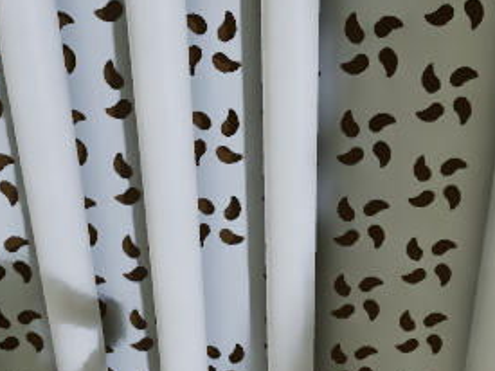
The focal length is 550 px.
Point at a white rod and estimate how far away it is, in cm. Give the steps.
Pixel: (290, 157)
Edges: (266, 244), (314, 244)
Size in the image = 314 − 266 = 48 px
True size ≈ 1.6 cm
Depth = focal length × true size ÷ size in the image = 550 × 1.6 ÷ 48 = 18.3 cm
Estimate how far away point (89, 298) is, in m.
0.190
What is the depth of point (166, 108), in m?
0.164
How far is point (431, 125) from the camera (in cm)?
18.2
